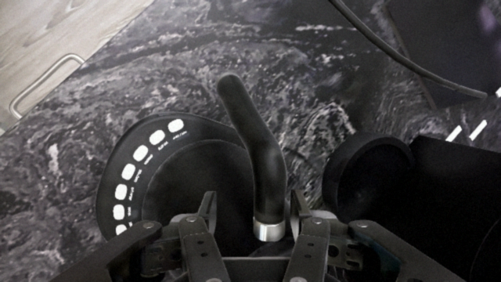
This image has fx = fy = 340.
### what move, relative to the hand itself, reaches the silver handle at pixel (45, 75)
0.254 meters to the left, 0.076 meters up and 0.231 meters forward to reach the silver handle at pixel (45, 75).

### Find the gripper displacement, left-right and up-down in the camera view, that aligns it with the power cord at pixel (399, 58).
Just 0.160 meters to the right and 0.095 meters up.

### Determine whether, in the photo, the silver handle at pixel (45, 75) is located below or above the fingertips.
The silver handle at pixel (45, 75) appears above the fingertips in the photo.

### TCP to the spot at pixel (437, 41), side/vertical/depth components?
0.255 meters to the right, 0.121 meters up and 0.287 meters forward to reach the spot at pixel (437, 41).

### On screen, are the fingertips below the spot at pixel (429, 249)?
No.

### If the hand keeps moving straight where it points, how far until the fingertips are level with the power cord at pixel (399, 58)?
About 0.183 meters.

